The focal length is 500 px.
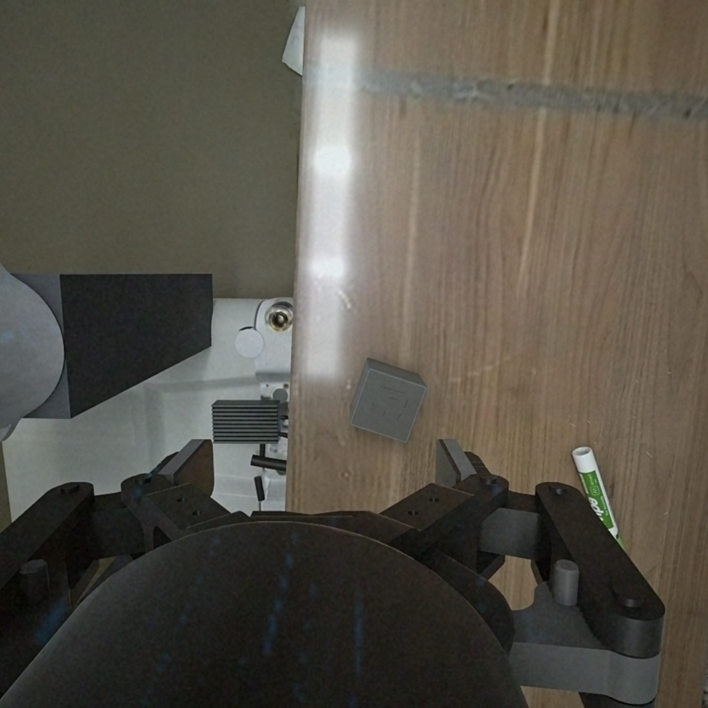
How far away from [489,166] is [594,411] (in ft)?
0.831

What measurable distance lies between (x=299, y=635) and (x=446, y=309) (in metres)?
0.437

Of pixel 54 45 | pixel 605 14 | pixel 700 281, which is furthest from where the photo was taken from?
pixel 54 45

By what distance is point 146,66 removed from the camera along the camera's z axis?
1.228 meters

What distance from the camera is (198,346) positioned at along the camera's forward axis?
2.920 ft

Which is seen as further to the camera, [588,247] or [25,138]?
[25,138]

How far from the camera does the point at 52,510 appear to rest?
12.7cm

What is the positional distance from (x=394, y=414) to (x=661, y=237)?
0.297 metres

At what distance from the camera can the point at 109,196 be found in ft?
4.189

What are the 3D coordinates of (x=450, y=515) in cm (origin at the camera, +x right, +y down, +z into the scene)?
(2.3, 3.8, 11.7)

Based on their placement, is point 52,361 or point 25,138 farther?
point 25,138

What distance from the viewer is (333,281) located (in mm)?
466

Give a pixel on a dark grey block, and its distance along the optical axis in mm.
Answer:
(387, 401), 427 mm

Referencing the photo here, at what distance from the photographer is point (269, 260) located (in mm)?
1304

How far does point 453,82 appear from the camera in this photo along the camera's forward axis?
0.438 meters

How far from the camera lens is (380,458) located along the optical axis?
19.42 inches

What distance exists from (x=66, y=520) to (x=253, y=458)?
0.888 meters

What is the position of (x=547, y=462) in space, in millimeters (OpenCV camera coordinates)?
(192, 108, 495)
